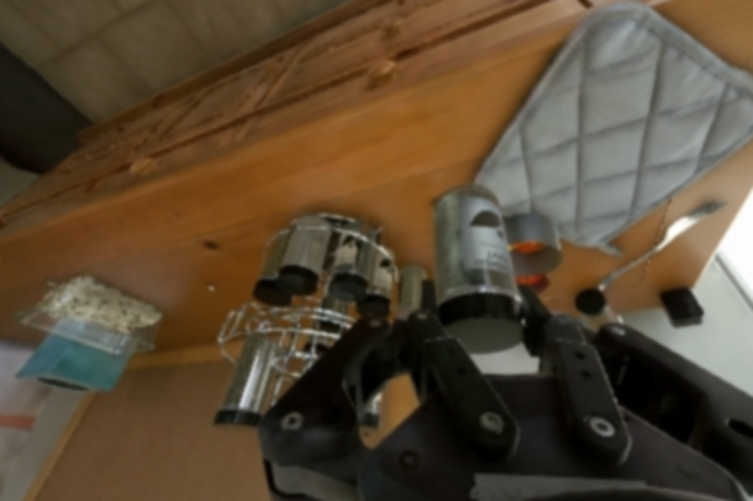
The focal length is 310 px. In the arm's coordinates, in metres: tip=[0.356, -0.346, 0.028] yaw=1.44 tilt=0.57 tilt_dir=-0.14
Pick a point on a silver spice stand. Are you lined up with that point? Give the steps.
Silver spice stand: pixel (334, 218)
Spot straight below the gripper: (466, 221)
Gap right in the picture ~ -0.143 m
Gap up in the picture ~ -0.128 m
Picture right, in the arm's axes = (cos(yaw), sin(yaw)) = (cos(1.44), sin(1.44)) = (0.130, 0.991)
Picture up, in the arm's axes = (-sin(yaw), cos(yaw)) = (-0.991, 0.130)
Move = gap right * picture right + gap up * picture up = -0.143 * (0.130, 0.991) + (-0.128) * (-0.991, 0.130) = (0.108, -0.158) m
Goal = tip + move = (0.356, -0.346) + (0.108, -0.158) = (0.464, -0.504) m
Distance to move = sqrt(0.108**2 + (-0.158)**2) = 0.191 m
Lined up (within 0.02 m)? 0.191 >= 0.02, so no
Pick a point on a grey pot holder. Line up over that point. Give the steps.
Grey pot holder: pixel (610, 133)
Spot straight below the gripper: (466, 221)
Gap right in the picture ~ 0.140 m
Gap up in the picture ~ 0.001 m
Picture right, in the arm's axes = (cos(yaw), sin(yaw)) = (cos(1.44), sin(1.44)) = (0.130, 0.991)
Picture up, in the arm's axes = (-sin(yaw), cos(yaw)) = (-0.991, 0.130)
Move = gap right * picture right + gap up * picture up = 0.140 * (0.130, 0.991) + 0.001 * (-0.991, 0.130) = (0.017, 0.139) m
Goal = tip + move = (0.356, -0.346) + (0.017, 0.139) = (0.373, -0.207) m
Distance to move = sqrt(0.017**2 + 0.139**2) = 0.140 m
Lined up before the move (within 0.02 m)? 0.140 >= 0.02, so no
